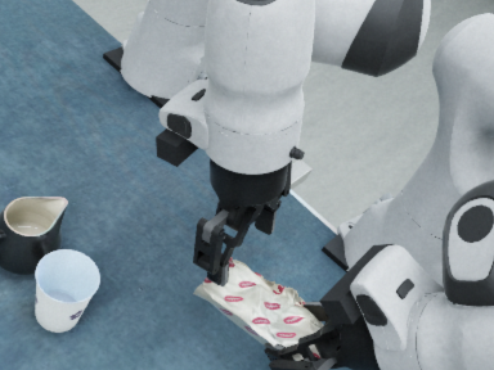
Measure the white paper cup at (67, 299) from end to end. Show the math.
True size ≈ 9.5 cm
Edges: (67, 249), (67, 329)
Size in the image = 329 - 249 = 80 px
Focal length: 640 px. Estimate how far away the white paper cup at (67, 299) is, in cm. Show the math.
Distance from the camera = focal length * true size / size in the image = 640 * 9.5 / 80 = 76.0 cm
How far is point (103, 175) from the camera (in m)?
0.945
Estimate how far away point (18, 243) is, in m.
0.754
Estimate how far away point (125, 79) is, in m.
1.096
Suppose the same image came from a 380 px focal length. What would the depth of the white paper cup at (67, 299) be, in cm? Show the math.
Distance from the camera = focal length * true size / size in the image = 380 * 9.5 / 80 = 45.1 cm
